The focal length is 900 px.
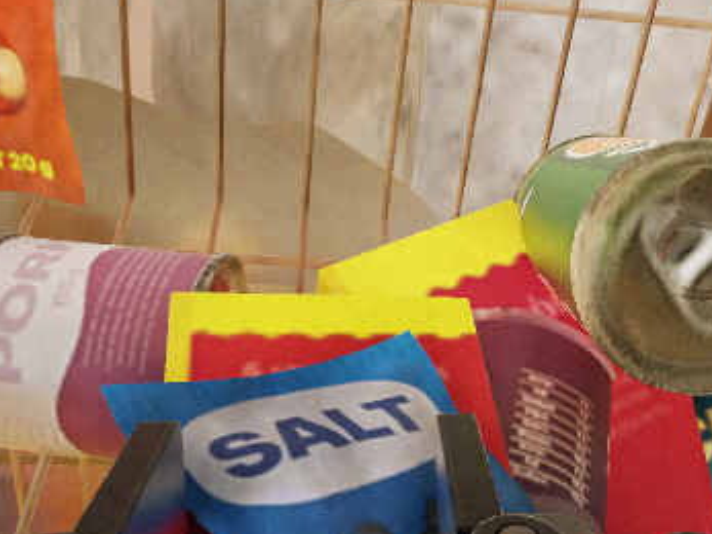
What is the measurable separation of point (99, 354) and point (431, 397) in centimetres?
7.6

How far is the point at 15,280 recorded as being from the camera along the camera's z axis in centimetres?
21.6

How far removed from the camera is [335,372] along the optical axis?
0.188 meters

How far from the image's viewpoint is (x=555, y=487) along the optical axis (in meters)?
0.183

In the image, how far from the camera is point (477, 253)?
0.249 metres

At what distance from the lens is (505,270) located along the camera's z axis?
24.4 cm

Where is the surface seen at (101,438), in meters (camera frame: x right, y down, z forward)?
(-0.057, 0.038, 0.214)

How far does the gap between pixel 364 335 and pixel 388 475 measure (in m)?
0.041

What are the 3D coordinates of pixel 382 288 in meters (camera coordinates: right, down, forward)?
(0.007, 0.005, 0.241)

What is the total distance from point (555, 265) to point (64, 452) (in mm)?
123

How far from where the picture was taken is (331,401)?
0.593ft

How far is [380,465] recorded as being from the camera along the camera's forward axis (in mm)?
165

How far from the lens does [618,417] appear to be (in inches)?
8.24

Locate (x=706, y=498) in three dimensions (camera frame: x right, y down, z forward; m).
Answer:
(0.075, 0.049, 0.194)

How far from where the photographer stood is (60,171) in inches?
9.26

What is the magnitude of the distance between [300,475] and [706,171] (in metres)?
0.101
